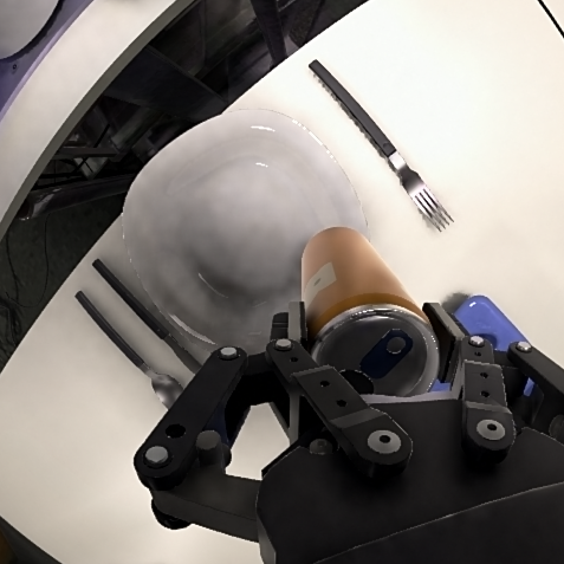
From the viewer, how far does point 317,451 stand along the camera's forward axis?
0.249ft

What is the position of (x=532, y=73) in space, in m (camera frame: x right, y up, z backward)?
(0.261, 0.214, -0.262)

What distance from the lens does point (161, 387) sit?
40.5 cm

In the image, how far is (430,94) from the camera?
0.28 m

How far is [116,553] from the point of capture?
23.31 inches

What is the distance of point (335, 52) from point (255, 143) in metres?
0.12

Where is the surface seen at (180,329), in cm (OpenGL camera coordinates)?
(-9.7, -4.6, -33.2)

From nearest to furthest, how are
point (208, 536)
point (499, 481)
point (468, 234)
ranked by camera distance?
point (499, 481) < point (468, 234) < point (208, 536)

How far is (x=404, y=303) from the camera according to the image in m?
0.13

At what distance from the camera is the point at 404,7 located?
25.6cm

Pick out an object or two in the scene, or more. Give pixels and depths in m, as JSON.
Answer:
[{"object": "knife", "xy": [137, 308], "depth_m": 0.363}, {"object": "fork", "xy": [414, 179], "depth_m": 0.309}]

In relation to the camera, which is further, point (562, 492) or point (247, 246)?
point (247, 246)

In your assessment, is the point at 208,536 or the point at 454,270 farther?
the point at 208,536

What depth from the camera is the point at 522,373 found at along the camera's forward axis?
10.7 centimetres

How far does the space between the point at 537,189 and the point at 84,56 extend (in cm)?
48.5

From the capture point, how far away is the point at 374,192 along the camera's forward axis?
0.32 metres

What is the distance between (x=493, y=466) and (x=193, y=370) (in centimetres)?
36.4

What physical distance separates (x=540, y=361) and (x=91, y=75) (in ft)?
1.31
